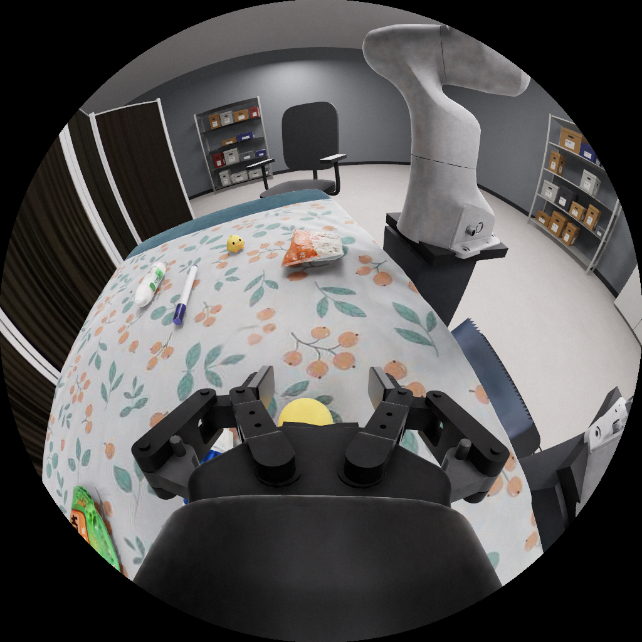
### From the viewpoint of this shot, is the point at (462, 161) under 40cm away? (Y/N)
Y

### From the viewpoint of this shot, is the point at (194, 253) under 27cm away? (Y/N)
N

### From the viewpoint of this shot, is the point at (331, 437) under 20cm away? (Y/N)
Y

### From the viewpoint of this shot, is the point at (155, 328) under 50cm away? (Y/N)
Y

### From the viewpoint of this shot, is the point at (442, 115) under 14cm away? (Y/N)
N

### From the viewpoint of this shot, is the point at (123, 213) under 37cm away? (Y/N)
N

